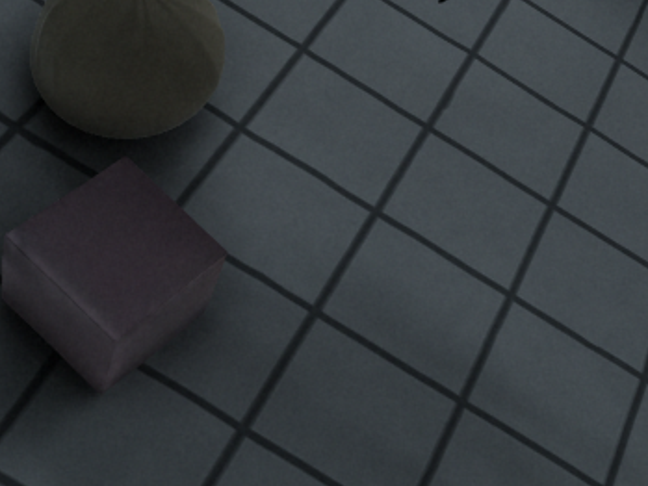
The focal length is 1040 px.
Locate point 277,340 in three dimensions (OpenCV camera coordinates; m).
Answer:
(-0.012, 0.026, 0.279)

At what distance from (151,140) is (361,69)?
0.075 metres

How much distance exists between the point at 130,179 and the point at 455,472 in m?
0.113

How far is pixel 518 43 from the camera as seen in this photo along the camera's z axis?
363 mm

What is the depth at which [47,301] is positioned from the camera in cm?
24.3

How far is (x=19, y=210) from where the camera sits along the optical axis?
0.908 ft

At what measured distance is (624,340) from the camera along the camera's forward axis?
0.312 m

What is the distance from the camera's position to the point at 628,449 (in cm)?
29.4

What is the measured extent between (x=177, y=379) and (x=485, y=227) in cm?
10.8

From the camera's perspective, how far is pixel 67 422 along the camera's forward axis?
254 millimetres

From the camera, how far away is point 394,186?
316 mm

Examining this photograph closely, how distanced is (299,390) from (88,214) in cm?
7.2

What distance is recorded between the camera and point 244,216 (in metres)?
0.296

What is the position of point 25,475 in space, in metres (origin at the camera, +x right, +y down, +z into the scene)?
(-0.067, 0.052, 0.246)
